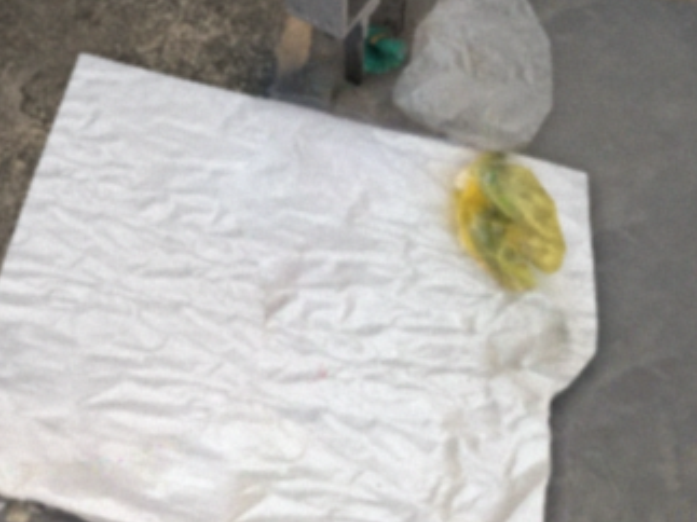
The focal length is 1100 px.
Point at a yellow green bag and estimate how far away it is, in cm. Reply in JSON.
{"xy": [503, 199], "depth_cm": 73.2}
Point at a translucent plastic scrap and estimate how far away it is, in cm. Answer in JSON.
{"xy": [482, 98], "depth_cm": 78.0}
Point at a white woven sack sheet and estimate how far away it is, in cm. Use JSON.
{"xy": [134, 348], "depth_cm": 70.0}
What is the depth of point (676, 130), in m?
0.80
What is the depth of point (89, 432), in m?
0.67
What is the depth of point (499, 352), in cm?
69.7
